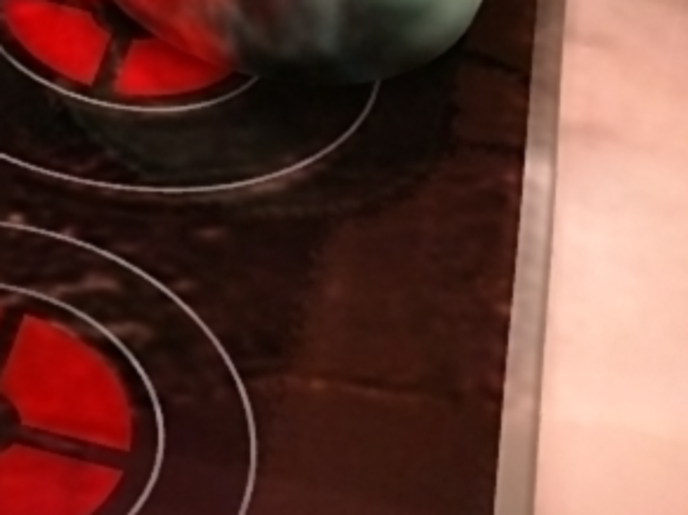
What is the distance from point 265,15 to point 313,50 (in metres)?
0.01

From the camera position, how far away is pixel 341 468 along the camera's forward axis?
267 mm

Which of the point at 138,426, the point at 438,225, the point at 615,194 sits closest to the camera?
the point at 138,426

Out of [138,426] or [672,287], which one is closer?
[138,426]

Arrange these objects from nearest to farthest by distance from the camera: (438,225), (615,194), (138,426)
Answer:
(138,426), (438,225), (615,194)

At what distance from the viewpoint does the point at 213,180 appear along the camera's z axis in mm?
310

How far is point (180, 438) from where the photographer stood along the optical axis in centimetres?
26.4

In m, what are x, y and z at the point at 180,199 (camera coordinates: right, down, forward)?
(-0.030, -0.011, 0.304)

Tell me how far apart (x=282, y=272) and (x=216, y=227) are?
1.5 centimetres

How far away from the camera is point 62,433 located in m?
0.26

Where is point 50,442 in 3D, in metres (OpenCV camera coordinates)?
(-0.046, 0.029, 0.258)

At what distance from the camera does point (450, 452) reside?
0.27 metres

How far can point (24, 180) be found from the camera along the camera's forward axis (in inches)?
11.76

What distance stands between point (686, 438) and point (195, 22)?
12.4cm

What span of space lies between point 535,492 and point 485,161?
0.269 feet

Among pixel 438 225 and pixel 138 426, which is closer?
pixel 138 426

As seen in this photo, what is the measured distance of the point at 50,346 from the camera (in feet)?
0.89

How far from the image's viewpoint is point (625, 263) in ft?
1.07

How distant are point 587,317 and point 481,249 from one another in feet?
0.08

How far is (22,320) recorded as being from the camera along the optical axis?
0.28m

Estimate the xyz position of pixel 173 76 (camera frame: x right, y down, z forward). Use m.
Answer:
(-0.034, -0.036, 0.329)

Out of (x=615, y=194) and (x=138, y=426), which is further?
(x=615, y=194)
